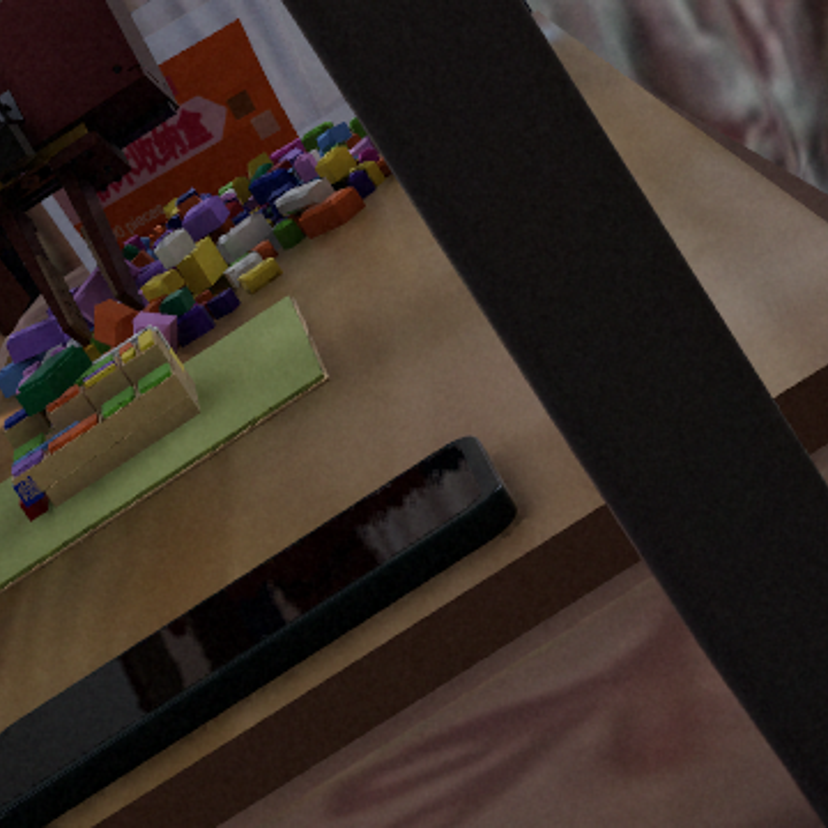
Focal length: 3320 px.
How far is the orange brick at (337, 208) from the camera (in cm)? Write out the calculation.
True size ≈ 2.9 cm
Opposite edges: (303, 229), (360, 195)
Size in pixels = √((360 - 303)² + (229 - 195)²) = 66 px
Distance from the camera = focal length · true size / size in pixels = 3320 · 2.9 / 66 = 145.9 cm
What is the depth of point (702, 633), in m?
0.562
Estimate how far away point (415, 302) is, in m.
1.183
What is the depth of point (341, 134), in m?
1.581
